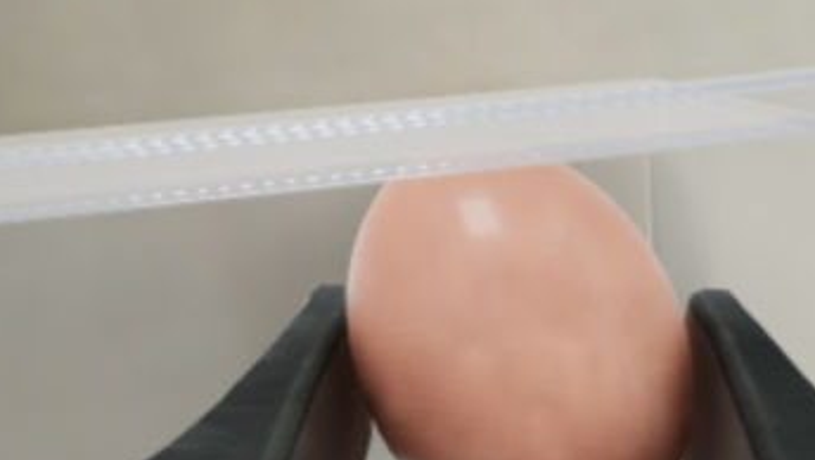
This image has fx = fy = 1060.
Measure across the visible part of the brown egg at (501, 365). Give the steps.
Physical size ≈ 4.1 cm
Opposite edges: (357, 381), (689, 345)
Apparent size = √((689 − 357)² + (381 − 345)²) = 334 px
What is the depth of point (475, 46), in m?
0.160
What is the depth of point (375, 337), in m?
0.124
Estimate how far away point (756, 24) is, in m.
0.165
